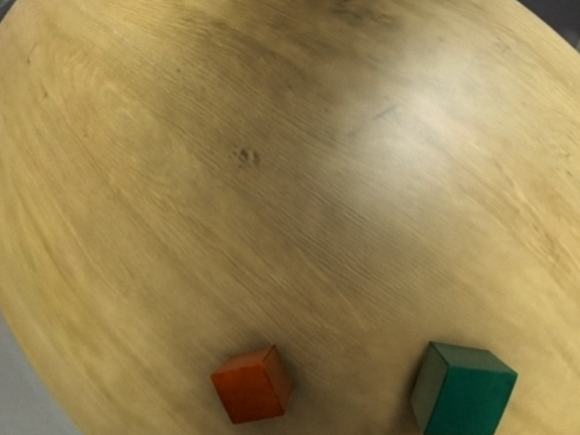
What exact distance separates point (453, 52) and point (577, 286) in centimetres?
22.0

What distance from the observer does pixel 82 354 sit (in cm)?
25.1

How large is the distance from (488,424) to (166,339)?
9.60 inches

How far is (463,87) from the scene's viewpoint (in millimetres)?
206

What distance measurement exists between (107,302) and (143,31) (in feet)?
0.878

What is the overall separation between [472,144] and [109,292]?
323 millimetres

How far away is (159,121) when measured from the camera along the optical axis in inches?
9.88

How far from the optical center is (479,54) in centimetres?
20.5

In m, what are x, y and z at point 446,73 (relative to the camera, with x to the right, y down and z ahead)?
(0.119, -0.117, 0.209)

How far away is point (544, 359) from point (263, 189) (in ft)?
0.859

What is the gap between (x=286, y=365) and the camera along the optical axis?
0.699 ft

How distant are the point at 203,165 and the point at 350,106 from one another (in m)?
0.119

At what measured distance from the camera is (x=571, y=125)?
0.605ft

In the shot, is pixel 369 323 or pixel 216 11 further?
pixel 216 11

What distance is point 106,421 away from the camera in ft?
0.792

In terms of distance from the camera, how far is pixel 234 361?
20.2cm

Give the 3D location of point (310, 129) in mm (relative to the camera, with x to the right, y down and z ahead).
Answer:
(14, -65, 225)

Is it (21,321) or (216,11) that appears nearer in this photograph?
(216,11)

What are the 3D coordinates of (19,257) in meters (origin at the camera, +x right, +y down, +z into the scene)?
(-0.325, 0.042, 0.280)

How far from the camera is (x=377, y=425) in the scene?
0.196 metres

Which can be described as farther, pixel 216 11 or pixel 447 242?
pixel 216 11
